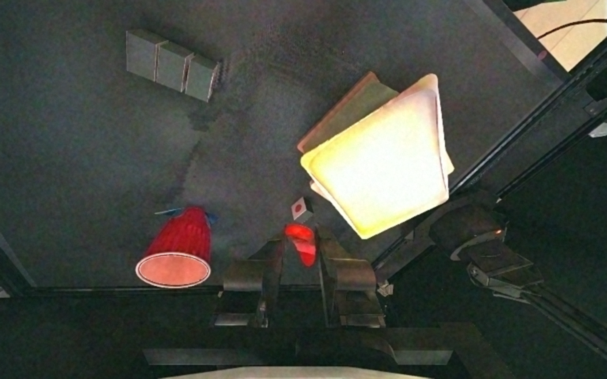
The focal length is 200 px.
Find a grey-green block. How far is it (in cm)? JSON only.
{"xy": [146, 64], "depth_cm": 19.5}
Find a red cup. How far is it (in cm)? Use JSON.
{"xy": [177, 249], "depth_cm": 28.6}
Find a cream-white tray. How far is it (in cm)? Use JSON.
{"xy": [379, 185], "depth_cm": 26.4}
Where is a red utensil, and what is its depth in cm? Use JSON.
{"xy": [307, 238], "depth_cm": 13.9}
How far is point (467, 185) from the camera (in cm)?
45.8
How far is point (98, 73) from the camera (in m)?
0.221
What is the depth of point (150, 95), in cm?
24.3
